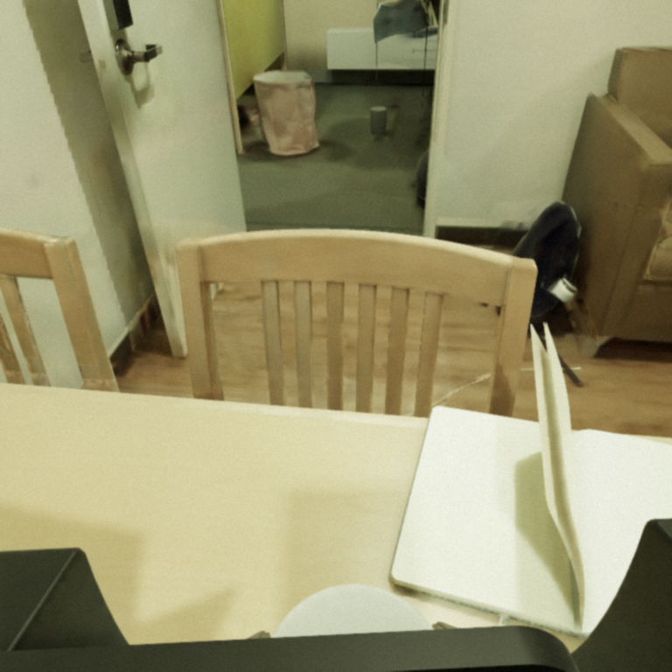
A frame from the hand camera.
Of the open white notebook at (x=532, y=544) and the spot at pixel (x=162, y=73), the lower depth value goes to the open white notebook at (x=532, y=544).
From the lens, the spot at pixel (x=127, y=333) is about 1.91 m away.
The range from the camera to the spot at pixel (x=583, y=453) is 0.53 m.
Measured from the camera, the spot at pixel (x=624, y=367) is 1.81 m away.
